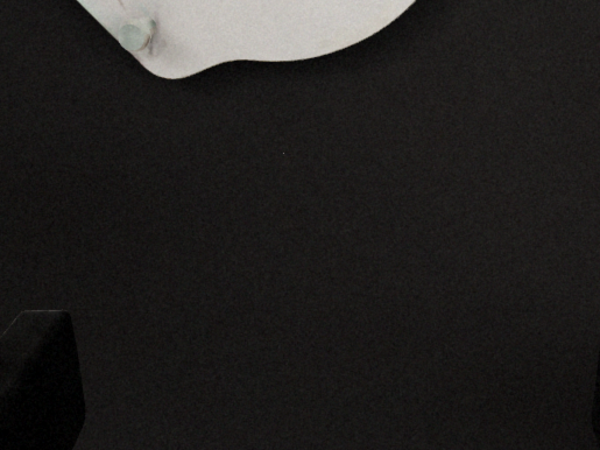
Is the surface at column 42, row 152 more than 7 inches from where the picture was taken? -> Yes.
Which object has the greater depth, the surface at column 331, row 290 or the surface at column 60, row 327? Use a full sentence. -> Of the pair the surface at column 331, row 290 and the surface at column 60, row 327, the one farther out is the surface at column 331, row 290.
How far away does the surface at column 484, row 0 sit from the point where this was shot? Use a full sentence. -> The surface at column 484, row 0 has a depth from the camera of 13.5 inches.
Need depth of the surface at column 70, row 98 from the camera. Use a full sentence. -> The surface at column 70, row 98 has a depth from the camera of 14.8 inches.
what is distance of the surface at column 39, row 160 to the camera
Use a full sentence. -> From where the picture was taken, the surface at column 39, row 160 is about 15.3 inches away.
Compute the depth of the surface at column 203, row 218 in camera coordinates. Use a full sentence. -> The distance between the camera and the surface at column 203, row 218 comes out to 15.5 inches.
